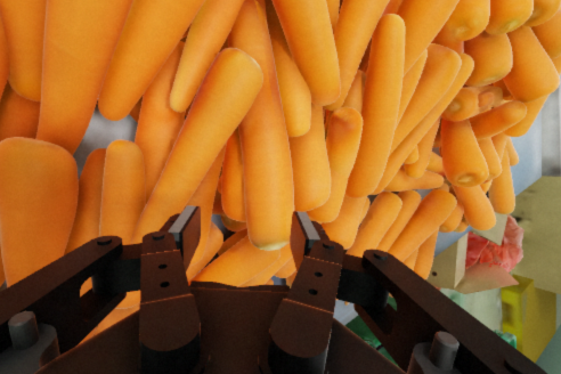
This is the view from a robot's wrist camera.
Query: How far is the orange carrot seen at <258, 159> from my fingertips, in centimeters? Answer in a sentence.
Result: Measured at the fingertips, my distance to the orange carrot seen at <258, 159> is 7 centimeters.
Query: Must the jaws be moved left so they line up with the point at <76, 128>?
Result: yes
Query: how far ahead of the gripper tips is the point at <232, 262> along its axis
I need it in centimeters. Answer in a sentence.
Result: Measured along the approach axis, the fingertips are short of the point at <232, 262> by 10 centimeters.
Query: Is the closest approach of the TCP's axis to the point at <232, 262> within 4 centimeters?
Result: no
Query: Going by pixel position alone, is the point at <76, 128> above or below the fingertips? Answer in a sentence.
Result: The point at <76, 128> appears above the fingertips in the photo.
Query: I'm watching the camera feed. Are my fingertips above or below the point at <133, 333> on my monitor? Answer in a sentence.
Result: In the shot, the fingertips are above the point at <133, 333>.
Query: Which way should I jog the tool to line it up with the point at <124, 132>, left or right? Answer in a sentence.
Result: The side of the gripper that the point at <124, 132> is on is the left.
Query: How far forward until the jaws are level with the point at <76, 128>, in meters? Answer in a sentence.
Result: Counting only the direction the gripper points, the point at <76, 128> is ahead of the jaw tips by 0.07 meters.
